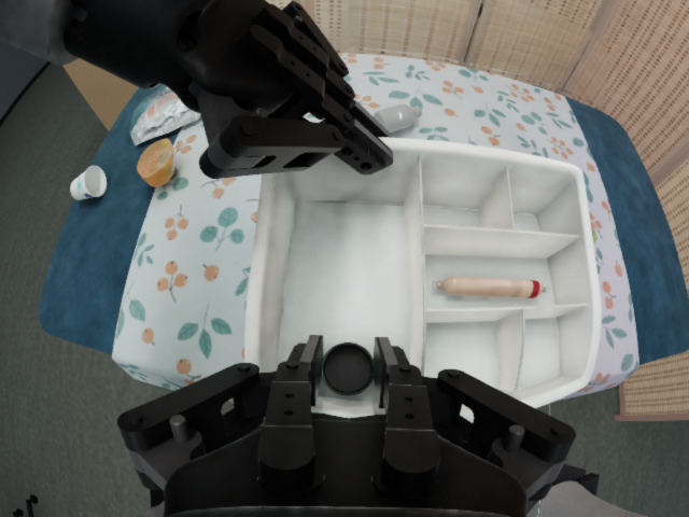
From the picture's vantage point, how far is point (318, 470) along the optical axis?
0.180 feet

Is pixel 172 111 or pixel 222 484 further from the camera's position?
pixel 172 111

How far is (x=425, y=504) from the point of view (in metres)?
0.044

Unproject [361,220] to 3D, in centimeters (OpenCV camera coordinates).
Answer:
(1.2, -2.7, 20.7)

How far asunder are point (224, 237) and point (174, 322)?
146mm

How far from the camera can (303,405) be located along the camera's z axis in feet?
0.244

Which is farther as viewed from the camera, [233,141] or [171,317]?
[171,317]

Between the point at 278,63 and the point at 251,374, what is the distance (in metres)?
0.119

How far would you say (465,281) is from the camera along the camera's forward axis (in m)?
0.175

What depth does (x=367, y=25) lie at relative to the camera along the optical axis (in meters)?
0.670

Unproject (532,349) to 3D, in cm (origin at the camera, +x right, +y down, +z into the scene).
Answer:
(13.0, 6.3, 17.1)

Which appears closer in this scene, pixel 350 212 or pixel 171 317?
pixel 350 212

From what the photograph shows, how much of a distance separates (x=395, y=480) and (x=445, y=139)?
0.552 m

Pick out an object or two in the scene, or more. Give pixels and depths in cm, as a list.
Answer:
- sausage (536,290): 17.4 cm
- black round cap (349,366): 15.7 cm
- orange jelly cup (159,151): 42.4 cm
- white paper cup (86,182): 45.6 cm
- bottle (389,120): 46.1 cm

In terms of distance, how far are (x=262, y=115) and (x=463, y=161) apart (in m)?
0.126

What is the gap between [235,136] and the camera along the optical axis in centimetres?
8.1

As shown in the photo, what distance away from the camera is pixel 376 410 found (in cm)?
14.6

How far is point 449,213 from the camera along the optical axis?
8.25 inches
